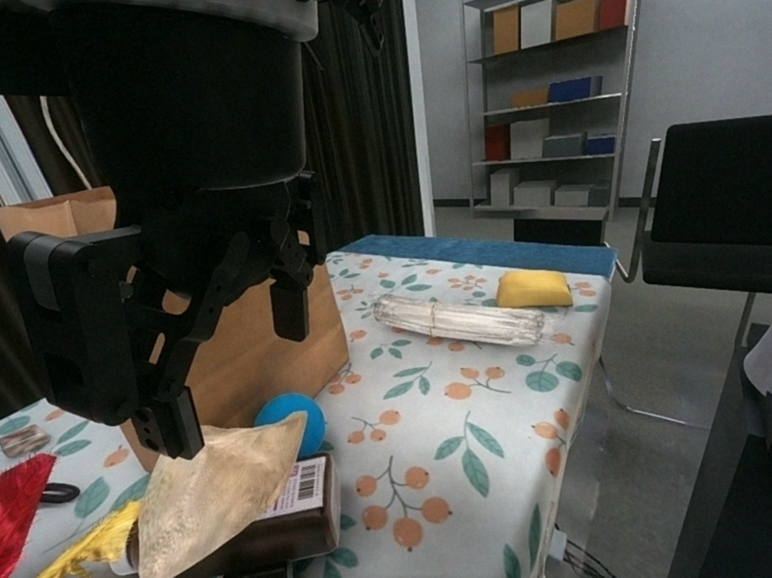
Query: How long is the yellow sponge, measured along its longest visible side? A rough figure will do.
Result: around 4 in
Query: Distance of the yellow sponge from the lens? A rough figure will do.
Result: Its depth is about 20 in.
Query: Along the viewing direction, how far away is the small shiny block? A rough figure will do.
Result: 16 in from the camera.
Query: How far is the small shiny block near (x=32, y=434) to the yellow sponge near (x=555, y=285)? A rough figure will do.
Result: roughly 26 in
